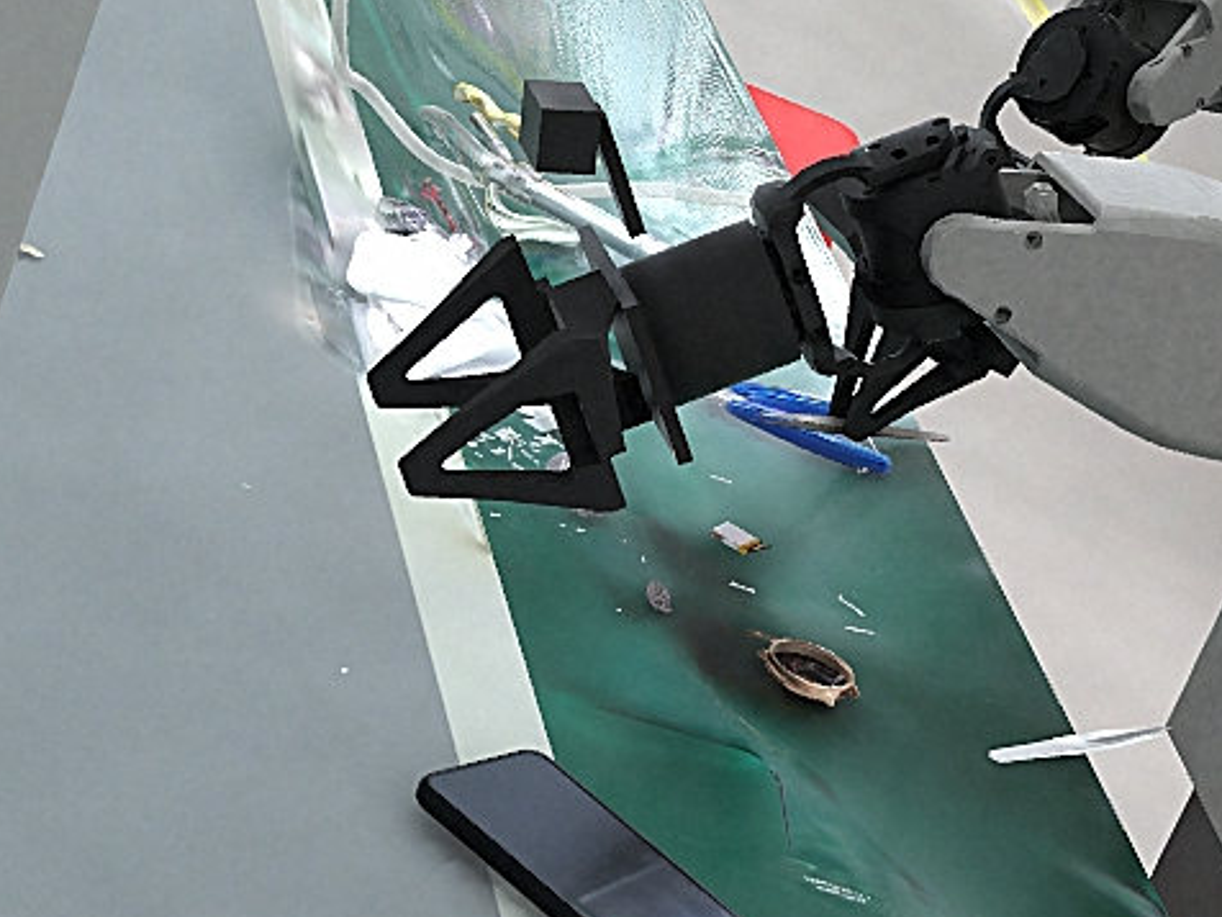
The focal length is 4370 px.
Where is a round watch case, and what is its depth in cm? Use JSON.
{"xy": [833, 674], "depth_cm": 210.5}
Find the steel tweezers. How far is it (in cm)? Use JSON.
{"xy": [1033, 751], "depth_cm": 211.7}
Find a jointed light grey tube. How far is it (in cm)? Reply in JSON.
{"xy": [535, 227], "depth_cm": 245.1}
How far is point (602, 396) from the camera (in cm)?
157.3
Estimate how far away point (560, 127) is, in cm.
158.4
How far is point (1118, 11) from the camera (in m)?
2.192
